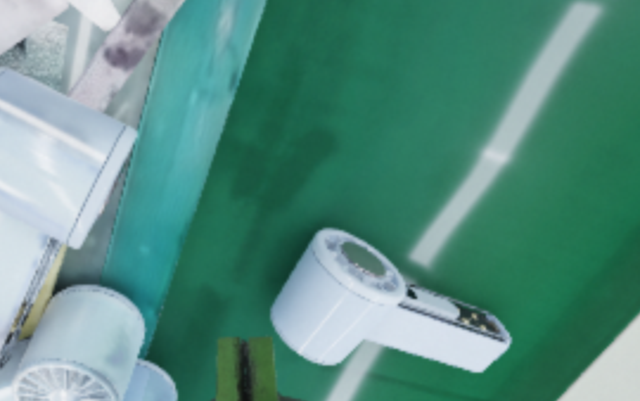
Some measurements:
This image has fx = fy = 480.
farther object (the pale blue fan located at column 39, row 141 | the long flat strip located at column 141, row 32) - the long flat strip
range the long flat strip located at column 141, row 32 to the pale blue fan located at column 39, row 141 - 7.0 cm
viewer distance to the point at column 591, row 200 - 33.2 cm
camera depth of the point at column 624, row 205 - 33.8 cm
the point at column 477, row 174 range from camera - 30.7 cm
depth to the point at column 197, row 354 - 32.4 cm
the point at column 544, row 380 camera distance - 40.1 cm
